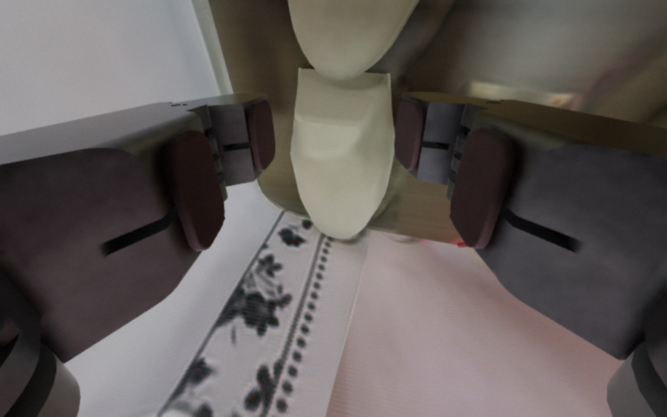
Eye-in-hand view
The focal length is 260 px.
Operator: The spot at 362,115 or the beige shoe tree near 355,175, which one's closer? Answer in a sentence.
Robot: Comparing the beige shoe tree near 355,175 and the spot at 362,115, the smaller distance from the camera belongs to the spot at 362,115.
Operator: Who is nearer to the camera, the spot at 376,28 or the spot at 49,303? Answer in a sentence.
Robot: Between the spot at 376,28 and the spot at 49,303, the one closer to the camera is the spot at 49,303.
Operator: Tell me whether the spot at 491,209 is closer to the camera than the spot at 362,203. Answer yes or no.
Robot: Yes.
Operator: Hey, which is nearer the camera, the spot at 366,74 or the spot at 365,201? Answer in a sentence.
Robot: Between the spot at 366,74 and the spot at 365,201, the one more in the foreground is the spot at 366,74.
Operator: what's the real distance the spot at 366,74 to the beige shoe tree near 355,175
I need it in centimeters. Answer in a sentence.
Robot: The spot at 366,74 and the beige shoe tree near 355,175 sit about 6.0 cm from each other.
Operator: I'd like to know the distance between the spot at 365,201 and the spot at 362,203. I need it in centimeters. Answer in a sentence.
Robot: In the real scene, the spot at 365,201 and the spot at 362,203 are separated by 0.3 cm, point to point.
